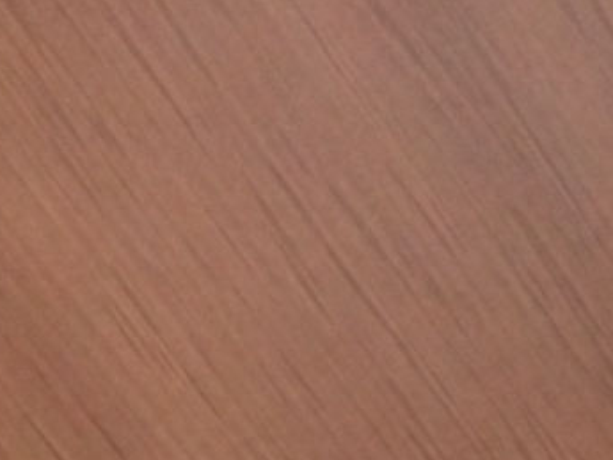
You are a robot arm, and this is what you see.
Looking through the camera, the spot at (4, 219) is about 13.8 cm away.
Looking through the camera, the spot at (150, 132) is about 14.1 cm away.
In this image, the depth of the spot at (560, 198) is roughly 15.3 cm.
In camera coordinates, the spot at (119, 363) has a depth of 14.2 cm.
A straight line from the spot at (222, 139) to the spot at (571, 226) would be 3.4 cm long.
